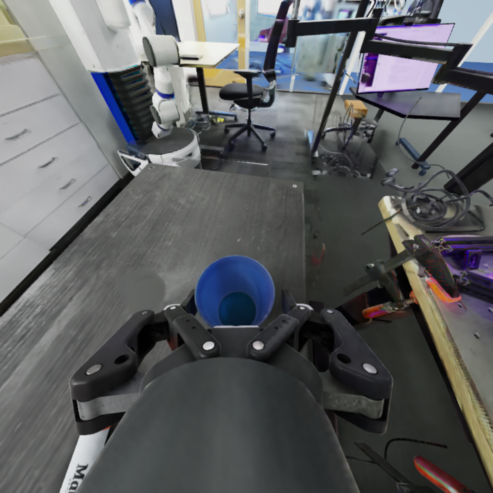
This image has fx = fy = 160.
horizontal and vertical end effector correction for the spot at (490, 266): 426 millimetres to the right, then 5 millimetres up.
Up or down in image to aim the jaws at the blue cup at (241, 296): Down.
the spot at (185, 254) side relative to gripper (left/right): Left.
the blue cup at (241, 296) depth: 230 millimetres.
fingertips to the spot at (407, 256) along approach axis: 117 millimetres.
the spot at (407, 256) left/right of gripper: Right.
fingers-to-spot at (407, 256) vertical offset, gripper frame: 18 millimetres up.
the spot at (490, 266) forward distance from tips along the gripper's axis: 99 millimetres.
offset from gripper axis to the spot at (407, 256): 299 millimetres to the right, then 18 millimetres up.
